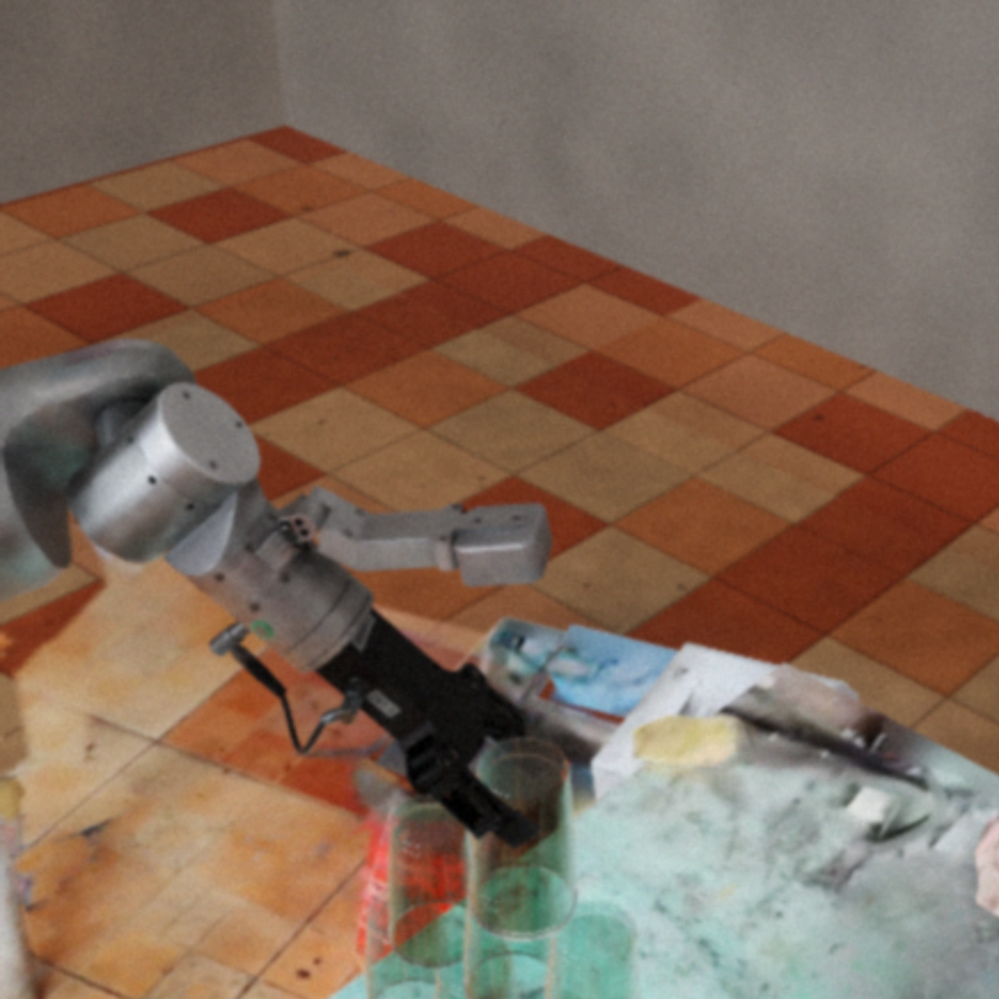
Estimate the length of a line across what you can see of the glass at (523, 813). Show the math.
True span ≈ 12.4 cm
Edges: (523, 738), (523, 941)
Span in pixels = 941 - 738 = 203 px
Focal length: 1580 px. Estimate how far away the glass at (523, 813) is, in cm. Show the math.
Depth = focal length · true span / span in pixels = 1580 · 12.4 / 203 = 96.5 cm
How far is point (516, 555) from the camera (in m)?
0.78
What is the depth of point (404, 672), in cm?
84.8
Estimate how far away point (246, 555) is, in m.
0.79
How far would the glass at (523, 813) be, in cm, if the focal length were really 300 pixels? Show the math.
Depth = focal length · true span / span in pixels = 300 · 12.4 / 203 = 18.3 cm
